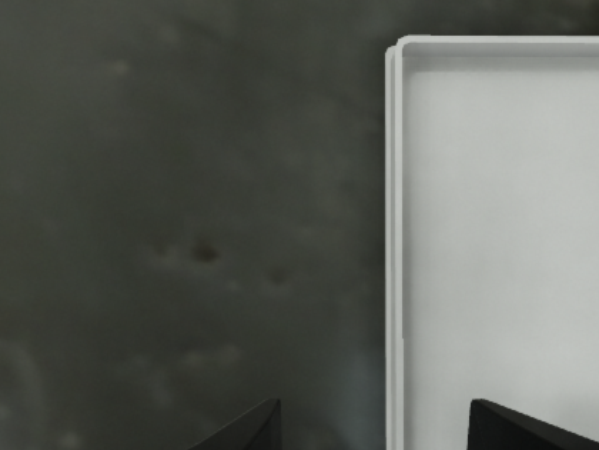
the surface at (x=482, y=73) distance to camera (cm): 12
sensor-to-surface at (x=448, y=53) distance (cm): 12
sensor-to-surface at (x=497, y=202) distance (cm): 12
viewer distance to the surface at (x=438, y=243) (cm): 12
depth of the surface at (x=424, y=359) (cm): 11
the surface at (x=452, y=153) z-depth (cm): 12
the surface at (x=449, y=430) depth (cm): 11
